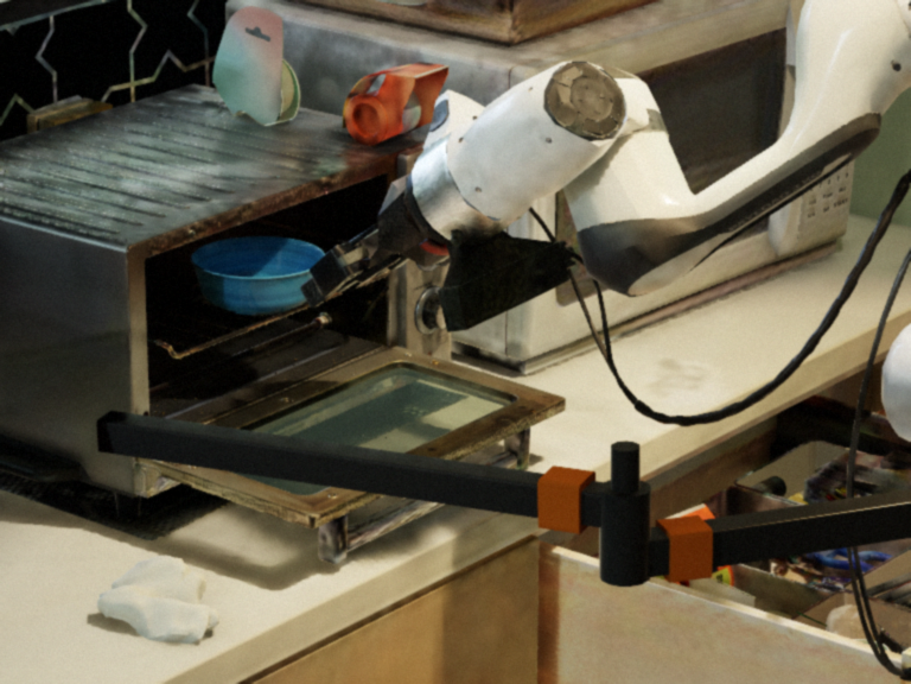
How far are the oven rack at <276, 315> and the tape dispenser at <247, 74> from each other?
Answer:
0.29 meters
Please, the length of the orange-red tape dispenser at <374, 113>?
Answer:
0.10 meters
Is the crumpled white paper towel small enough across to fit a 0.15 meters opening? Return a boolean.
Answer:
true
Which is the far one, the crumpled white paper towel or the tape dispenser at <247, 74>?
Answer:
the tape dispenser
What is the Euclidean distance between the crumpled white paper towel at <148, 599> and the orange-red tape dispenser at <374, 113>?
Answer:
0.57 meters
